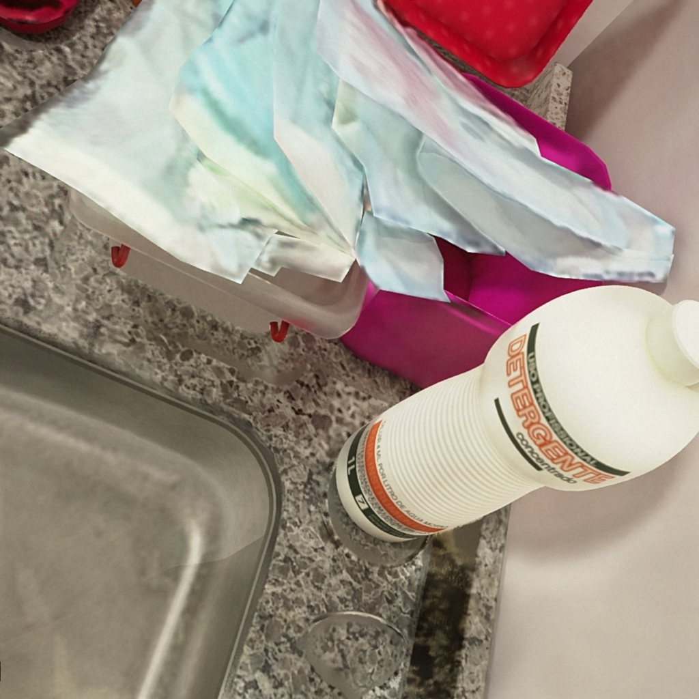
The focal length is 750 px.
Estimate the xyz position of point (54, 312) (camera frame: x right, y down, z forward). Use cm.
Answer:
(-17.7, -2.2, 44.9)

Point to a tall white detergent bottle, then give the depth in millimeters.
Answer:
(447,439), 381 millimeters

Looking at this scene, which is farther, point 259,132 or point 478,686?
point 478,686

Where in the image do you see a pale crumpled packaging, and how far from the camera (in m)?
[331,261], 0.362 m

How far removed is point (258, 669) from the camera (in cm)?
42.5

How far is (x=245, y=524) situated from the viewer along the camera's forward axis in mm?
509

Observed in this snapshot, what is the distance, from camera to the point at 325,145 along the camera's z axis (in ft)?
1.23

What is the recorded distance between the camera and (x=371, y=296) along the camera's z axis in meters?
0.46

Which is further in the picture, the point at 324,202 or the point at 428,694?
the point at 428,694

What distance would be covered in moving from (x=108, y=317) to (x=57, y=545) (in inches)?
6.71

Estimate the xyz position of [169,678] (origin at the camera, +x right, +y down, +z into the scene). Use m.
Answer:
(-0.120, 0.219, 0.500)

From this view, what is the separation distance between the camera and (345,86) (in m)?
0.38

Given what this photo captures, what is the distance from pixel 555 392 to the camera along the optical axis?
0.30m

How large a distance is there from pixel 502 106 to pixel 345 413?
0.23 meters

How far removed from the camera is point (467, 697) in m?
0.41

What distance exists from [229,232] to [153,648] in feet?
1.05

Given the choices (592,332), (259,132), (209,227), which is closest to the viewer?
(592,332)

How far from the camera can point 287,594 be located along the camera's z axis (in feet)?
1.47

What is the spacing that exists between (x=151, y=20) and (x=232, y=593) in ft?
1.12
